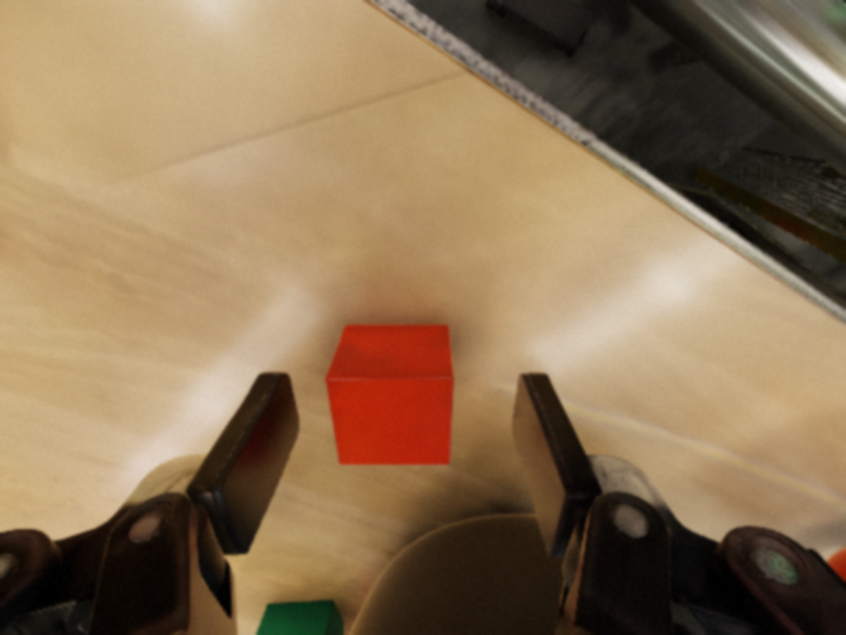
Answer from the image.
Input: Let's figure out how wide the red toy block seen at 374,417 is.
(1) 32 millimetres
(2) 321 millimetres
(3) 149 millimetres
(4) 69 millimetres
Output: (1) 32 millimetres
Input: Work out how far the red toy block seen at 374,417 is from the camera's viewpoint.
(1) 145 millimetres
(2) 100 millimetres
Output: (2) 100 millimetres
